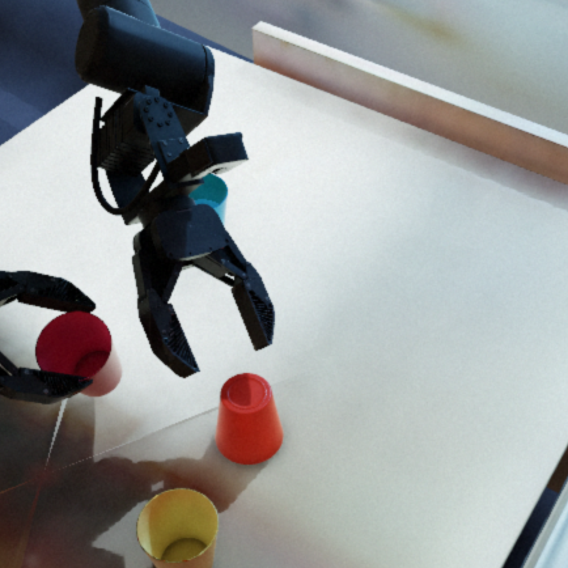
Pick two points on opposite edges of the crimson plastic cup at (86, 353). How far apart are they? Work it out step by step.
Real size ≈ 9.3 cm
Opposite edges: (43, 328), (121, 373)
Size in pixels = sqrt((121 - 43)^2 + (373 - 328)^2) = 90 px
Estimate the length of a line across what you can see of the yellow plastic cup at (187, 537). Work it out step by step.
Real size ≈ 7.6 cm
Opposite edges: (136, 530), (215, 542)
Size in pixels = sqrt((215 - 136)^2 + (542 - 530)^2) = 80 px
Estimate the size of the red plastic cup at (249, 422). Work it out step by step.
Real size ≈ 10.1 cm
Opposite edges: (249, 373), (249, 464)
Size in pixels = 464 - 373 = 91 px
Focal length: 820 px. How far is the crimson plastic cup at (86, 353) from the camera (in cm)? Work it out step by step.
Depth = focal length * real size / size in pixels = 820 * 9.3 / 90 = 84.7 cm
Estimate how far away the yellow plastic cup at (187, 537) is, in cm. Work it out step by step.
Depth = focal length * real size / size in pixels = 820 * 7.6 / 80 = 77.9 cm
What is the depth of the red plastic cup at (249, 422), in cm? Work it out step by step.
Depth = focal length * real size / size in pixels = 820 * 10.1 / 91 = 91.0 cm
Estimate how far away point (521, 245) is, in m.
1.109
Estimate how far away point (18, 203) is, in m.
1.137
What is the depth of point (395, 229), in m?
1.122
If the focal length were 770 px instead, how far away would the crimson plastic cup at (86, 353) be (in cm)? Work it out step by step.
Depth = focal length * real size / size in pixels = 770 * 9.3 / 90 = 79.6 cm
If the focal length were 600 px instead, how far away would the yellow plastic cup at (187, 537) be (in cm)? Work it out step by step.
Depth = focal length * real size / size in pixels = 600 * 7.6 / 80 = 57.0 cm
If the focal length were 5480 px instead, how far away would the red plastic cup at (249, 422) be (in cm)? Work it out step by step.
Depth = focal length * real size / size in pixels = 5480 * 10.1 / 91 = 608.2 cm
